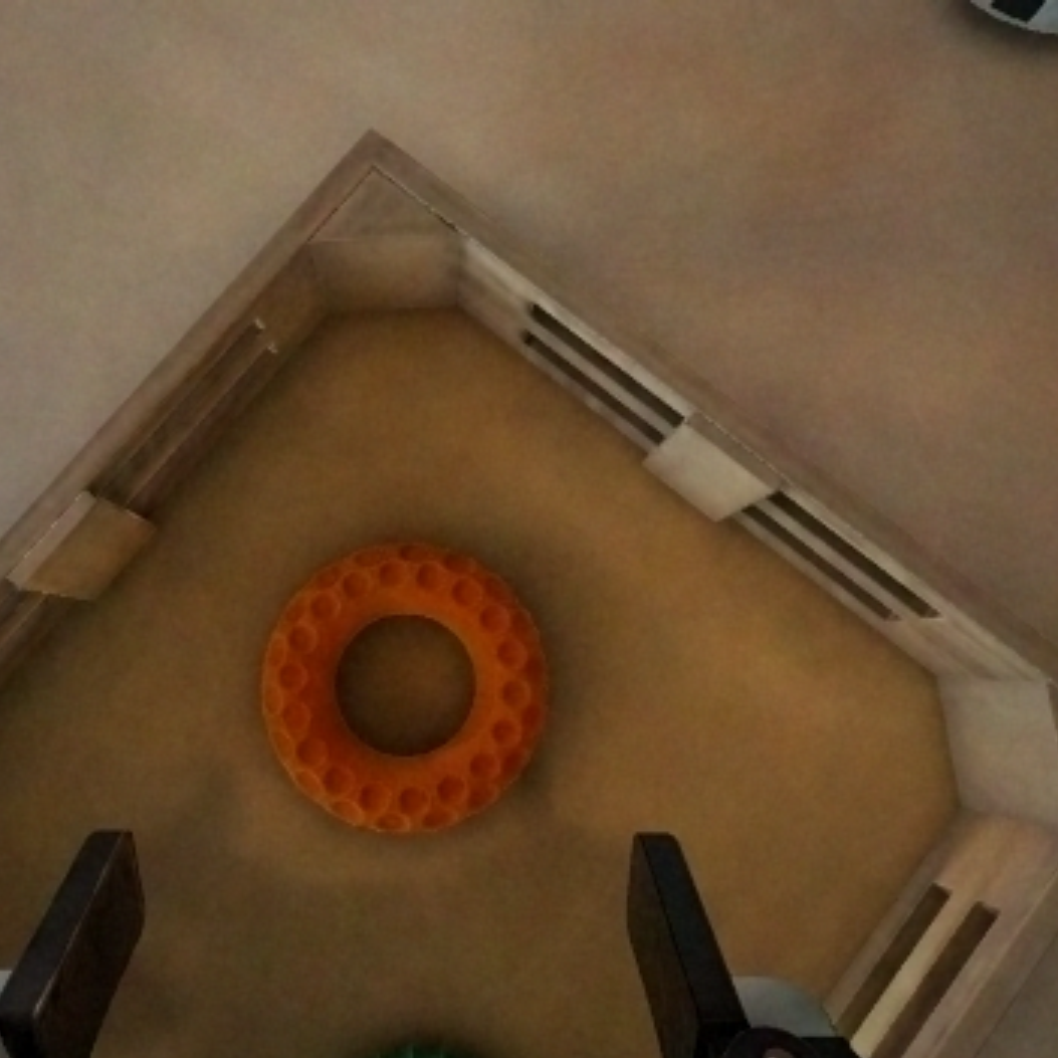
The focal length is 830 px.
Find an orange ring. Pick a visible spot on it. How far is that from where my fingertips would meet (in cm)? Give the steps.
Where the fingertips would meet: at (391, 829), depth ≈ 15.9 cm
Orange ring: at (411, 788), depth ≈ 24.6 cm
Ahead = object depth - fingertip depth = 24.6 - 15.9 = 8.7 cm
Right of the fingertips ≈ 0.1 cm
Down from the fingertips ≈ 1.8 cm
Distance = √(ahead² + right² + down²) = √(8.7² + 0.1² + 1.8²) = 8.9 cm
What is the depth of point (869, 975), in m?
0.250
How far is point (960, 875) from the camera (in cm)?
24.5
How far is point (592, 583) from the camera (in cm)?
27.6
